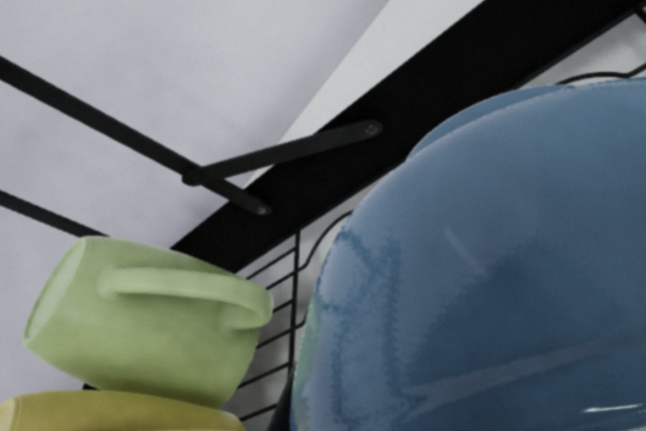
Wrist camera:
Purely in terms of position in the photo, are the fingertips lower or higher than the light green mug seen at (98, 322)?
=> The fingertips are lower in the photo.
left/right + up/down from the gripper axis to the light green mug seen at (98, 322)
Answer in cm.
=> The gripper should go 11.2 cm to the left and 9.2 cm down.
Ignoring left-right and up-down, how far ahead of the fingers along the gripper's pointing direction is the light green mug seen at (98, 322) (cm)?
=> Looks like 9.3 cm.
